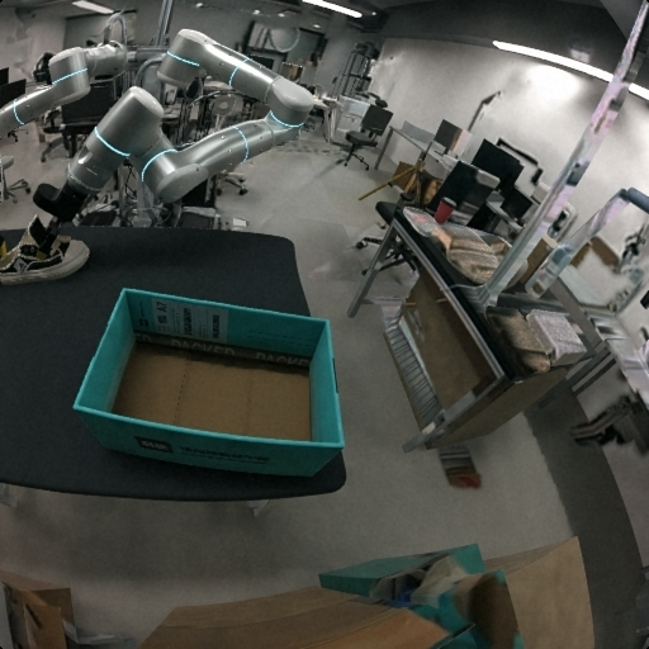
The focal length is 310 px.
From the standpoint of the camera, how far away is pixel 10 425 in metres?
0.331

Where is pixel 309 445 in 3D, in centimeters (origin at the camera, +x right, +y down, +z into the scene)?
(-1.8, 14.8, 36.6)

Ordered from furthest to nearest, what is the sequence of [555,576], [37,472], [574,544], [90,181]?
[574,544], [555,576], [90,181], [37,472]

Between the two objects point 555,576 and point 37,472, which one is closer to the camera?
point 37,472

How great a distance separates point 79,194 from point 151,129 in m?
0.204

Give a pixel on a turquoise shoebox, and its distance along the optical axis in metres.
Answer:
[280,403], 0.549 metres

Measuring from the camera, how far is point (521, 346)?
35.68 inches

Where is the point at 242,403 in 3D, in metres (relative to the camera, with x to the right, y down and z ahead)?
(-0.144, 0.139, 0.529)

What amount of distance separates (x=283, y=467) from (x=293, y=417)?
0.117 meters

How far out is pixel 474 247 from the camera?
3.860ft

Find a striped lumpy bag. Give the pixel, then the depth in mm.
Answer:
(469, 250), 1140 mm

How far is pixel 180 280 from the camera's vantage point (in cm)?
68.0

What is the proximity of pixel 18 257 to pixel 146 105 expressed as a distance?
457 millimetres

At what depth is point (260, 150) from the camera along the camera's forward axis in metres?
0.691

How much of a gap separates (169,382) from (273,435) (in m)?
0.206

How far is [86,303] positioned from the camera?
550 mm

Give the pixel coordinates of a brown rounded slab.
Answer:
(527,361)

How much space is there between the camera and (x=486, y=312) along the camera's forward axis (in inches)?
39.42

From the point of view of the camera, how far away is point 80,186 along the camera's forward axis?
451 millimetres

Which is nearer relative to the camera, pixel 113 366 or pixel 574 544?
pixel 113 366
